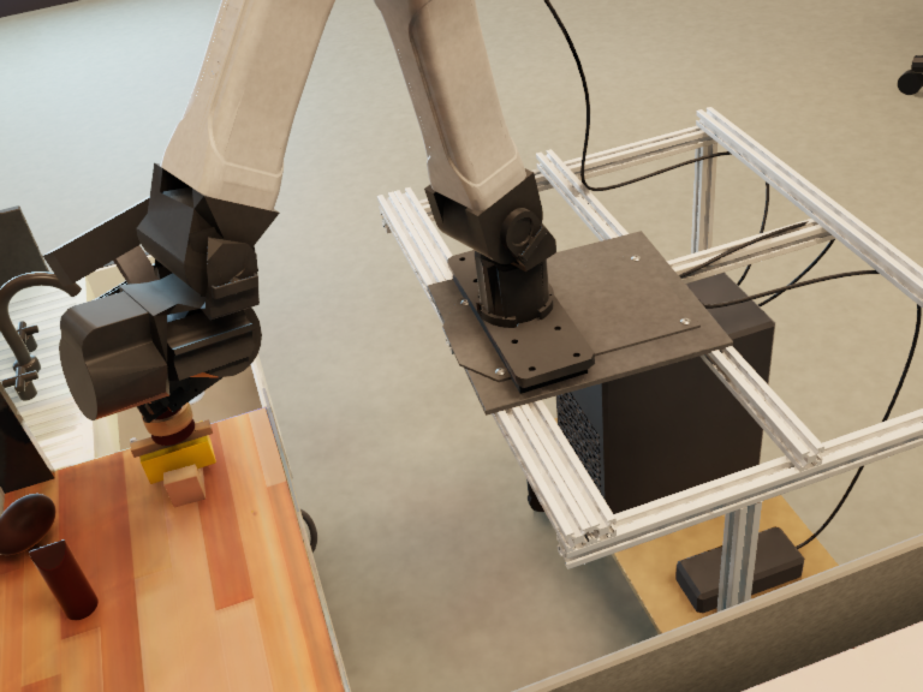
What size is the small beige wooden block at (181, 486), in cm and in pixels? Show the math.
Actual size ≈ 3.3 cm
Endpoints: (167, 490), (204, 480)
Size in the image = √((204 - 167)² + (490 - 480)²) = 38 px
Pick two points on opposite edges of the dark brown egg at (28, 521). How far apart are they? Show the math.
Actual size ≈ 4.5 cm
Endpoints: (28, 494), (28, 549)
Size in the image = 549 - 494 = 55 px
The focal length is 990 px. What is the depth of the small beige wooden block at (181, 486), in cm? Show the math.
Distance = focal length · actual size / size in the image = 990 · 3.3 / 38 = 86.0 cm
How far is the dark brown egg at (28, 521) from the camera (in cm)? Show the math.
Distance = focal length · actual size / size in the image = 990 · 4.5 / 55 = 81.0 cm
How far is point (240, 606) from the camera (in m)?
0.779
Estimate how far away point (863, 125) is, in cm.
232.8
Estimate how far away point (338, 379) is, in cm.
182.3
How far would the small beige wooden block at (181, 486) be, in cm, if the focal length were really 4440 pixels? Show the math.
Distance = focal length · actual size / size in the image = 4440 · 3.3 / 38 = 385.6 cm
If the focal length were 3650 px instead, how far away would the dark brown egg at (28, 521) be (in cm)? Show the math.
Distance = focal length · actual size / size in the image = 3650 · 4.5 / 55 = 298.6 cm
